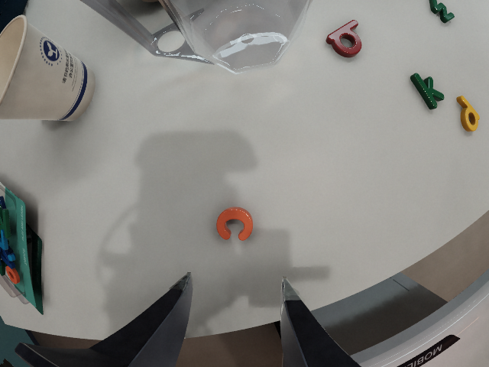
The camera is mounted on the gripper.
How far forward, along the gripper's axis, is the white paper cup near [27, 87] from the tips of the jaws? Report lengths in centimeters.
Approximately 0.9 centimeters.
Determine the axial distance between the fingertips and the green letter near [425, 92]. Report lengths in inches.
Estimated 2.8 inches.
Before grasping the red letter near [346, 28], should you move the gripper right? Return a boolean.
True
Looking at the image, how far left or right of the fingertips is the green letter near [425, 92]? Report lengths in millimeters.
For the green letter near [425, 92]: 137 millimeters to the right.
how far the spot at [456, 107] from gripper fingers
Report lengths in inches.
About 8.8 inches.
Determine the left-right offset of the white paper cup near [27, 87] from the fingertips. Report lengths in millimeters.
127 millimeters to the left or so.
